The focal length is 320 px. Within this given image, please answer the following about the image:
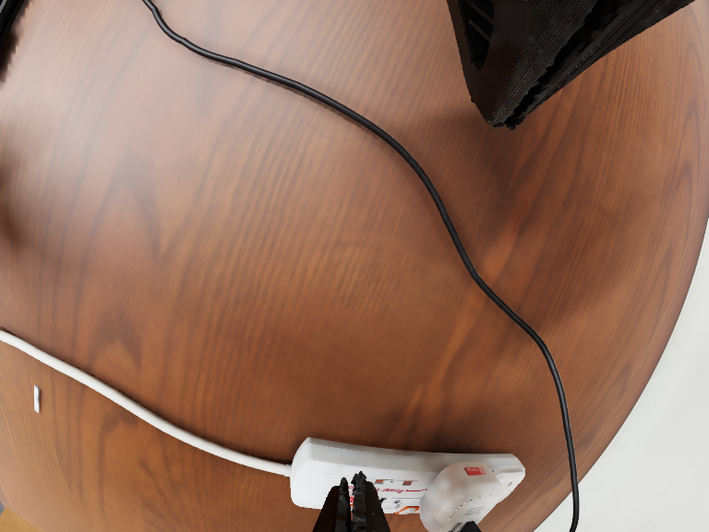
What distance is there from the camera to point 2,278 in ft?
0.448

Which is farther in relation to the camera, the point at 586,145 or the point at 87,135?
the point at 586,145

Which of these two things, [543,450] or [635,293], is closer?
[635,293]

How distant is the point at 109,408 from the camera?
0.174 m

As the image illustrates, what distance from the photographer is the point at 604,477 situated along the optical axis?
27.5 centimetres

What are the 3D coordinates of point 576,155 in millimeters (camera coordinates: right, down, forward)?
(159, -79, 184)

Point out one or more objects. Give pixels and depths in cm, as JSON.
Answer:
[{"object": "black cable", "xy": [569, 436], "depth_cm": 13.5}, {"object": "white power adapter", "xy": [452, 492], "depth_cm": 17.3}, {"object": "white power cord", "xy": [226, 453], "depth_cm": 18.9}]

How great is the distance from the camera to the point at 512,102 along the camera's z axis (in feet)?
0.190

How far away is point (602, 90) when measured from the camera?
175mm

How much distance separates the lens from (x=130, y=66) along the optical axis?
5.03 inches

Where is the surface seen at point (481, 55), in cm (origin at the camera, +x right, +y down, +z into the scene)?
(3.0, -4.9, 6.1)

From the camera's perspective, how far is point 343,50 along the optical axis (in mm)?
147

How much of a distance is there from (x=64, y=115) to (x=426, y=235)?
0.780 ft

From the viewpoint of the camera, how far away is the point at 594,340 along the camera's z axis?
230mm

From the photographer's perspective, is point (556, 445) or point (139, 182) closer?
point (139, 182)

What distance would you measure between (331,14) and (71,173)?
0.585ft

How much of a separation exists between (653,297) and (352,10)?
0.377 m

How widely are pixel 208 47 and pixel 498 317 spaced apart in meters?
0.243
